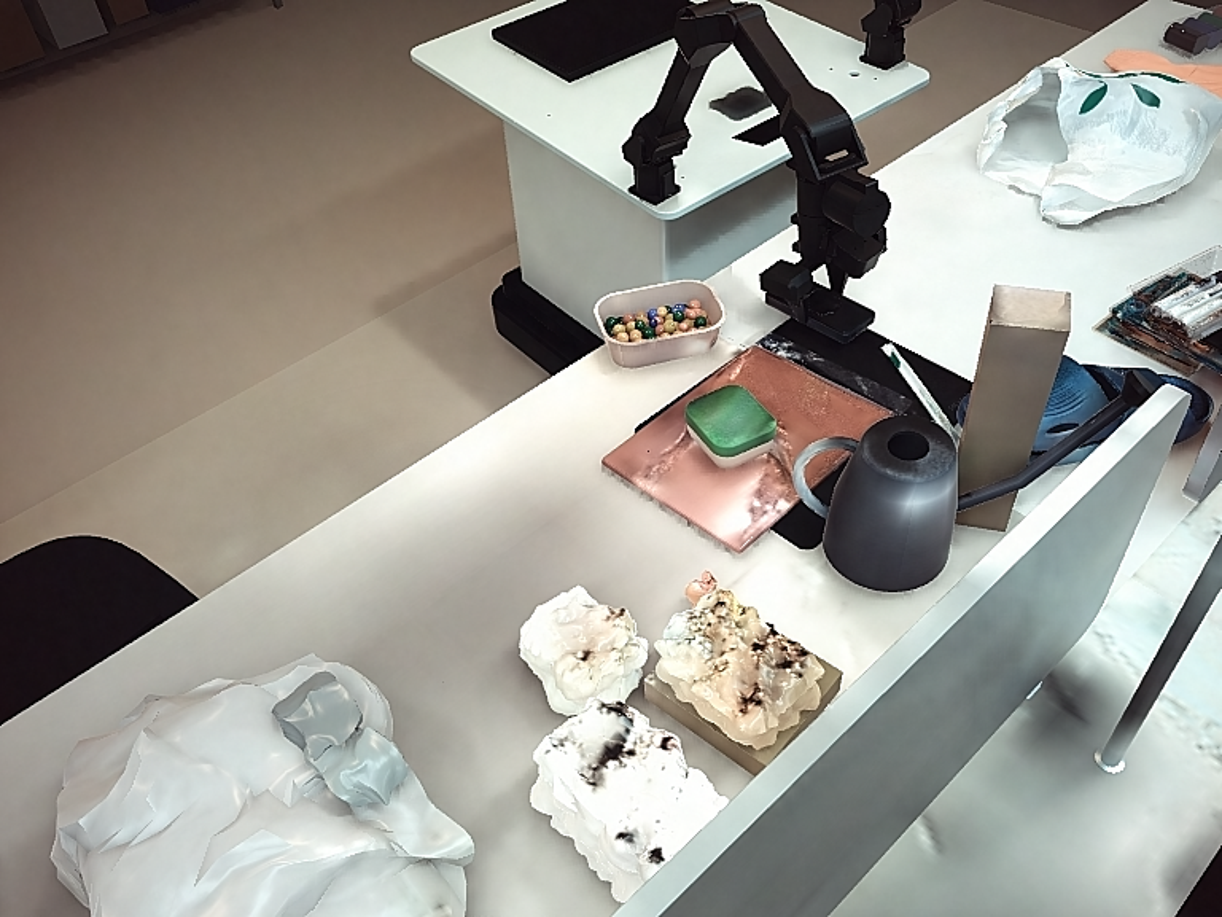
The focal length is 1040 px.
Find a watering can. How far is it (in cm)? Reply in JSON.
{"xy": [901, 467], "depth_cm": 101.9}
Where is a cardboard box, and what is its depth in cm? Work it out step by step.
Location: (995, 416)
Edges: (972, 384), (1048, 400)
Span in pixels = √((1048 − 972)² + (400 − 384)²) = 78 px
True span ≈ 7.3 cm
Distance = focal length × true span ÷ span in pixels = 1040 × 7.3 ÷ 78 = 97.3 cm
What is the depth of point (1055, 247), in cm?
154.0
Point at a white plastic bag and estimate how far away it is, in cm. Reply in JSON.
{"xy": [1140, 156], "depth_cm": 157.7}
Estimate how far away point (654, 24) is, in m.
2.093
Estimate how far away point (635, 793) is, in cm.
86.7
